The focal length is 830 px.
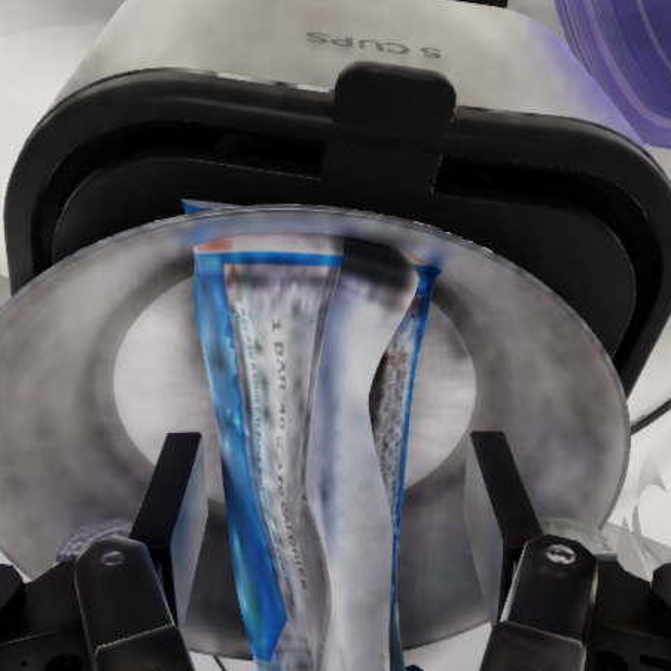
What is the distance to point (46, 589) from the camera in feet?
0.433

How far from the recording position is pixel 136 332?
175 mm

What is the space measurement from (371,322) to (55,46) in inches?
12.10

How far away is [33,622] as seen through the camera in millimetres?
126

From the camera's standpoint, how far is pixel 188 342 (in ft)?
0.581

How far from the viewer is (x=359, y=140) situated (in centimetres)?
14.9

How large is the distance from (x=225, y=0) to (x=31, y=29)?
247 millimetres

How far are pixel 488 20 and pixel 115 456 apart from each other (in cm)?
13.9

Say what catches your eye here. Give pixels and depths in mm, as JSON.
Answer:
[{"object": "blue packet", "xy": [331, 496], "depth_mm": 160}]

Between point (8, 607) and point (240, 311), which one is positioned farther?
point (240, 311)

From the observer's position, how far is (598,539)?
0.470ft

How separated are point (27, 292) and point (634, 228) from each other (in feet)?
0.383

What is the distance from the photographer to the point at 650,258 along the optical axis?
0.569 feet

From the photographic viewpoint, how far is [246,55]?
6.19 inches

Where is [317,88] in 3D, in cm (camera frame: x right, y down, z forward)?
(-0.3, -4.5, 15.1)

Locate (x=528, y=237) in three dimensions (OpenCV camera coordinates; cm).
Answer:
(3.8, -1.9, 16.3)

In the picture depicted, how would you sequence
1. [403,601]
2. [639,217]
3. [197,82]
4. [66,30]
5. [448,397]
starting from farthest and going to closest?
1. [66,30]
2. [403,601]
3. [448,397]
4. [639,217]
5. [197,82]

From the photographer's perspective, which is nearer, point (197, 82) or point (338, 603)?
point (197, 82)
